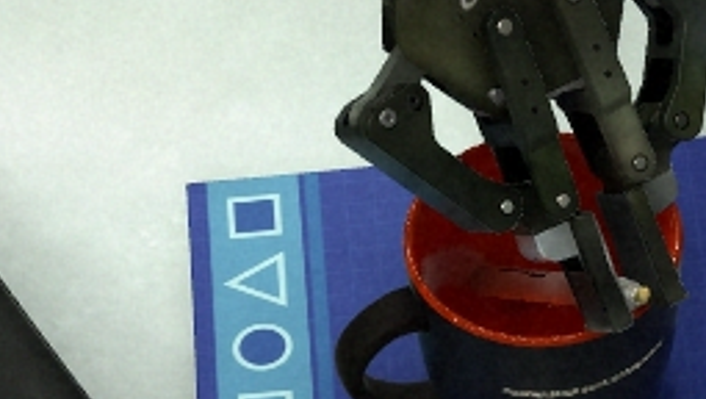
How far from point (x=674, y=37) is the white marker @ (x=530, y=284)?
(1) 0.11 m
(2) 0.05 m
(3) 0.23 m
(1) 0.11 m
Point (x=474, y=203) is it farther from camera than point (x=6, y=264)?
(1) No
(2) Yes
(1) No
depth from camera for the white marker @ (x=530, y=284)
(1) 2.53 m
(2) 0.65 m
(3) 1.61 m
(4) 1.02 m
(3) 1.61 m
Checking: how far is point (x=635, y=134) from my camera right now?
(1) 1.53 m
(2) 5.69 m
(3) 2.95 m
(4) 10.95 m
(1) 1.53 m
